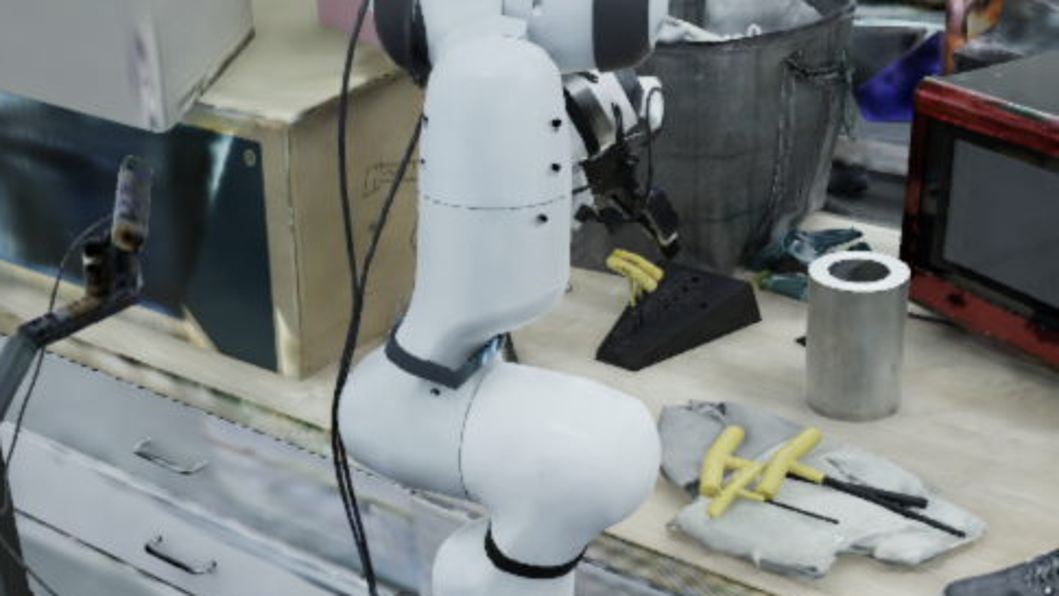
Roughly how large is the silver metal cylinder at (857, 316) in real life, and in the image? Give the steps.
True span ≈ 18.1 cm
Endpoints: (853, 423), (860, 251)
Span in pixels = √((860 - 853)² + (423 - 251)²) = 172 px
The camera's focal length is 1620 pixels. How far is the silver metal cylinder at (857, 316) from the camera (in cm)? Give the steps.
Distance = focal length · true span / span in pixels = 1620 · 18.1 / 172 = 170.5 cm
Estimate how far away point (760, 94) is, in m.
1.960
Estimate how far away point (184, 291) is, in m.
1.979
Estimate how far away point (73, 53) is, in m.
1.796
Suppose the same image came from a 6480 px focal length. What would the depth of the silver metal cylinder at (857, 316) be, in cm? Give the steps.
Distance = focal length · true span / span in pixels = 6480 · 18.1 / 172 = 681.9 cm
